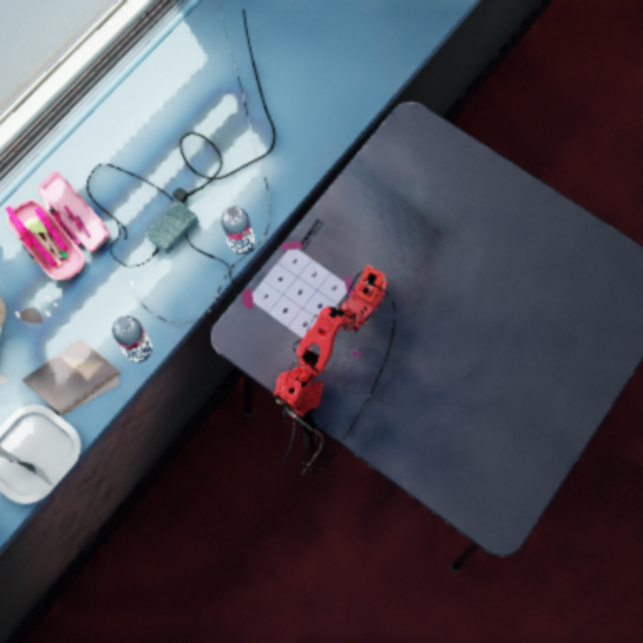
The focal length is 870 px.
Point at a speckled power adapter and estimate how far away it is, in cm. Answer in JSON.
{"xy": [163, 236], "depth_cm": 212.1}
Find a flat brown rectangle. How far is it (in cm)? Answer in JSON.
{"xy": [67, 379], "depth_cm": 201.8}
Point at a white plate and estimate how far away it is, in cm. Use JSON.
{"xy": [54, 441], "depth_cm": 197.0}
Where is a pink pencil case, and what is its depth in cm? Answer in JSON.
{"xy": [59, 200], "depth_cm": 216.3}
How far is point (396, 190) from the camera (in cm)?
219.4
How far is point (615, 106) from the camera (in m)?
3.164
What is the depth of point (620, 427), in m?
2.739
